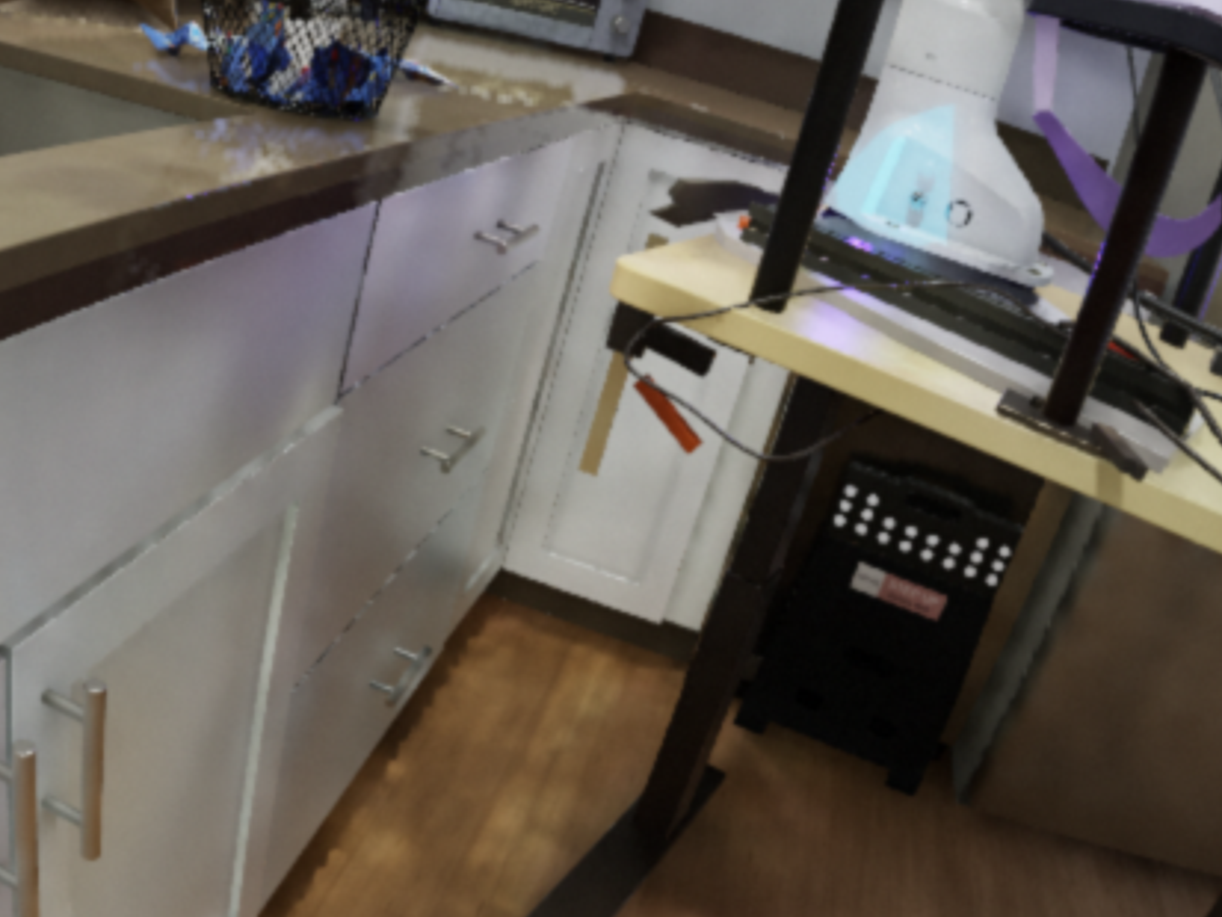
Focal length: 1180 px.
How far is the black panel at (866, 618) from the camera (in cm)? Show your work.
Real size ≈ 29.3 cm
Edges: (796, 588), (969, 662)
Apparent size = √((969 − 796)² + (662 − 588)²) = 188 px
Depth = focal length × real size ÷ apparent size = 1180 × 29.3 ÷ 188 = 183.9 cm
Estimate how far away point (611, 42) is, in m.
2.00
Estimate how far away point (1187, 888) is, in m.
1.69
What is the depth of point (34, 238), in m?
0.42
